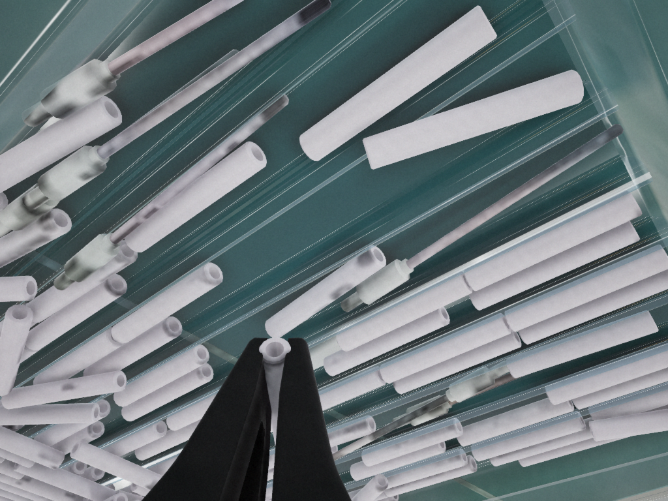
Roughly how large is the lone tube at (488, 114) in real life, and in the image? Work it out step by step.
Real span: about 3.8 cm
Opposite edges: (366, 154), (582, 84)
Span in pixels = sqrt((582 - 366)^2 + (154 - 84)^2) = 227 px
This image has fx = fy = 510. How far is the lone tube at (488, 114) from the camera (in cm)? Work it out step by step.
Distance = focal length * real span / span in pixels = 510 * 3.8 / 227 = 8.5 cm
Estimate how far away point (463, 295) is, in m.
0.121
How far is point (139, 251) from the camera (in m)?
0.115
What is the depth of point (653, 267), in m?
0.114
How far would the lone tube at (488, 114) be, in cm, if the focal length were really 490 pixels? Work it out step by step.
Distance = focal length * real span / span in pixels = 490 * 3.8 / 227 = 8.2 cm
